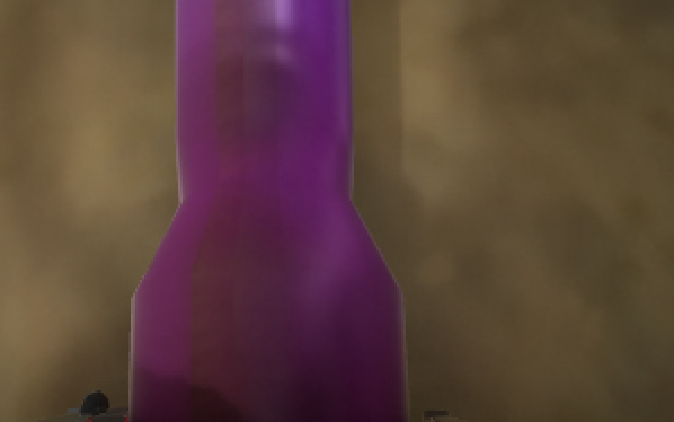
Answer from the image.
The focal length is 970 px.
Compute the depth of the purple screwdriver located at 246,274 in camera coordinates.
[a] 0.06 metres
[b] 0.04 metres
[c] 0.10 metres
Answer: [a]
Is the surface at 332,262 more remote from the camera than the surface at 449,287?
[a] Yes
[b] No
Answer: [b]
What's the as-the-crow-flies distance from the purple screwdriver located at 246,274 to the surface at 127,62?
[a] 0.04 metres
[b] 0.09 metres
Answer: [a]
distance camera the surface at 127,62
[a] 0.10 metres
[b] 0.14 metres
[c] 0.07 metres
[d] 0.05 metres
Answer: [a]
how much further is the surface at 652,154 than the surface at 136,382 from the cam
[a] 0.02 metres
[b] 0.04 metres
Answer: [b]
Can you tell how far the surface at 167,118 is from the camera?
[a] 0.20 metres
[b] 0.04 metres
[c] 0.09 metres
Answer: [c]
How far is the surface at 449,317 from me, looking through this camera?
[a] 0.06 metres
[b] 0.09 metres
Answer: [b]
